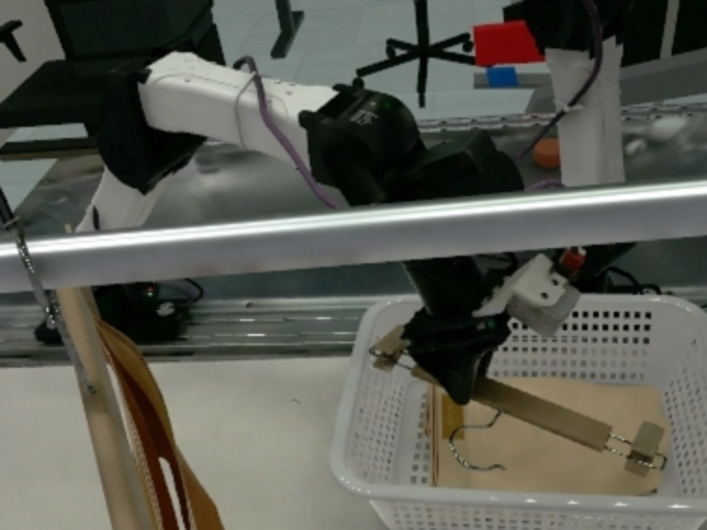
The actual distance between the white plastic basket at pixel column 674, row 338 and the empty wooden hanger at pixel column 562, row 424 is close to 0.198 metres.
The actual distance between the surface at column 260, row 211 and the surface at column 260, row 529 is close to 0.593 metres.
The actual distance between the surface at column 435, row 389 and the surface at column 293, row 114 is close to 0.359 metres.
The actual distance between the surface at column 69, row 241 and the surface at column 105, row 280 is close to 0.018 metres.
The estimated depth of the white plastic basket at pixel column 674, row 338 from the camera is 0.787 metres.
